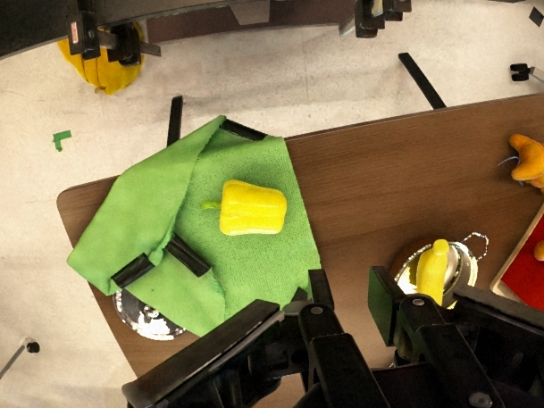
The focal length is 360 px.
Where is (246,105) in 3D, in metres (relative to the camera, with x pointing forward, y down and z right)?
(0.987, -0.274, -0.073)

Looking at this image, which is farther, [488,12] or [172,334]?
[488,12]

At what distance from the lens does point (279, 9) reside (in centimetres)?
86.0

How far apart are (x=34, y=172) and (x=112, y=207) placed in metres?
0.971

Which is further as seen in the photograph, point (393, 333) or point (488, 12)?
point (488, 12)

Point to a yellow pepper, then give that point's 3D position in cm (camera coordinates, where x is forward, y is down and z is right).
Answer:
[269, 208], at (30.1, 0.4, -0.2)

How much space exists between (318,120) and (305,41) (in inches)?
9.00

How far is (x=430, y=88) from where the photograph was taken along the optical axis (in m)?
0.827

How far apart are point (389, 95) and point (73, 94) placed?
952 mm

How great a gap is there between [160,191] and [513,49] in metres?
1.165

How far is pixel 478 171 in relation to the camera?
0.337 m

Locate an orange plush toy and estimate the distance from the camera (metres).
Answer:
(534, 153), 0.291 metres

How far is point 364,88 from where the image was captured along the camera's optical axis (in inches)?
38.24

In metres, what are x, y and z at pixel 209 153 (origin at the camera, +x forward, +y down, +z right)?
(0.329, -0.047, -0.058)

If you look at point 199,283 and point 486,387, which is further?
point 199,283

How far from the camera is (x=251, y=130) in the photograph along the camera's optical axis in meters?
0.364

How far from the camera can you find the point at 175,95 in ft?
3.195

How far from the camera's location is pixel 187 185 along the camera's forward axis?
33.1 cm

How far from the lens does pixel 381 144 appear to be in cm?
32.6
